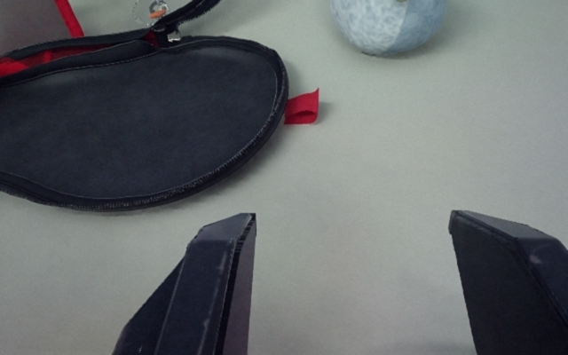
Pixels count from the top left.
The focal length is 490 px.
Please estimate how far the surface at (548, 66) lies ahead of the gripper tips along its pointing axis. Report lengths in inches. I'd say 8.6 inches.
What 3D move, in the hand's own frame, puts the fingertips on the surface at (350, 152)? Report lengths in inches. It's 0.7 inches right, 2.4 inches down and 6.5 inches forward in the gripper's frame.
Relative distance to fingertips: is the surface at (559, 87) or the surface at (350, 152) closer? That would be the surface at (350, 152).
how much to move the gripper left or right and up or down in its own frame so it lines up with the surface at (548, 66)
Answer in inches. Move 5.8 inches right and 0.9 inches down.
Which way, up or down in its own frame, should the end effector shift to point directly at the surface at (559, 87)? You'd move down.
